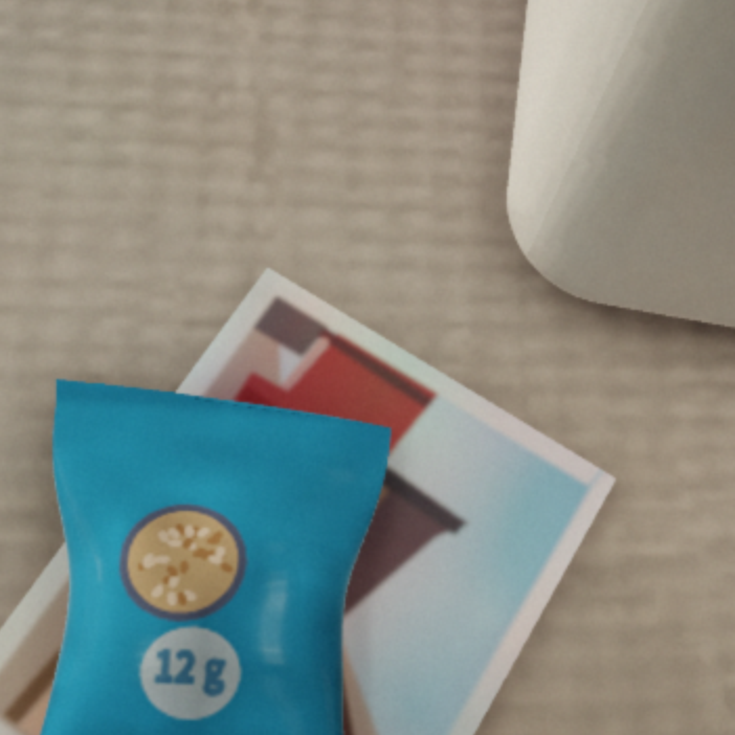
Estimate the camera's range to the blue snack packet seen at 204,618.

22 centimeters.

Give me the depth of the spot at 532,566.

26 centimeters.

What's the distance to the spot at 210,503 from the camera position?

23 centimeters.

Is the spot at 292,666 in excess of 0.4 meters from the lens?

No.

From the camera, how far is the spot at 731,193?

23 centimeters.

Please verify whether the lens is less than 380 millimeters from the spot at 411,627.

Yes.

